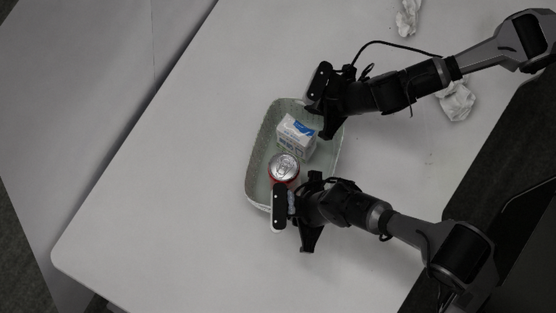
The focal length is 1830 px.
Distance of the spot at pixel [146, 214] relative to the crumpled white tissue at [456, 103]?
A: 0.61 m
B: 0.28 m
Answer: A
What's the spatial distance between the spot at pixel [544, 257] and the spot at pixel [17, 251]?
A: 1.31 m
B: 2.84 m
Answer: A
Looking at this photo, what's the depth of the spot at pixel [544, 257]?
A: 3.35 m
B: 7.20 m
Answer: A
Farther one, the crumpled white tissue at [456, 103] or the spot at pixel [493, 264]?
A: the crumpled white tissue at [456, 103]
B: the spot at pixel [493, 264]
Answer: A
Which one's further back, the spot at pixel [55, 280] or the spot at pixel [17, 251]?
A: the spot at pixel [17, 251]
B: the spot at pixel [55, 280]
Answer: A
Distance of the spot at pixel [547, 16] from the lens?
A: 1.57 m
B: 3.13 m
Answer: B
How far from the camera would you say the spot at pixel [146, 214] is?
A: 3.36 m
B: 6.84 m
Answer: A
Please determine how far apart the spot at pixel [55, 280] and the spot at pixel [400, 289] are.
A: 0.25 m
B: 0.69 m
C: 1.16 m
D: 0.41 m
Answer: B
